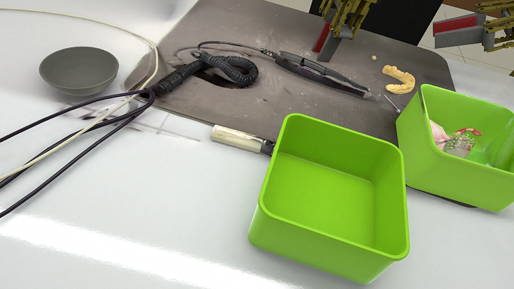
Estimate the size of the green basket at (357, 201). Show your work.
True span ≈ 15.4 cm
Opposite edges: (265, 176), (408, 224)
Span in the image = √((408 − 265)² + (224 − 176)²) = 151 px
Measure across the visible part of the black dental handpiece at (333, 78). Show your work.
True span ≈ 20.4 cm
Opposite edges: (260, 49), (379, 97)
Span in the image = √((379 − 260)² + (97 − 49)²) = 128 px
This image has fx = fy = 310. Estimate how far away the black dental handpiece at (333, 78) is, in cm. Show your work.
Distance = focal length × true span ÷ span in the image = 310 × 20.4 ÷ 128 = 49.4 cm
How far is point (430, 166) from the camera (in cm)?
35.9
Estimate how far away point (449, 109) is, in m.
0.447
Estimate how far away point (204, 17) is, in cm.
58.2
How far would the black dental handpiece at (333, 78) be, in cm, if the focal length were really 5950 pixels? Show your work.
Distance = focal length × true span ÷ span in the image = 5950 × 20.4 ÷ 128 = 948.3 cm
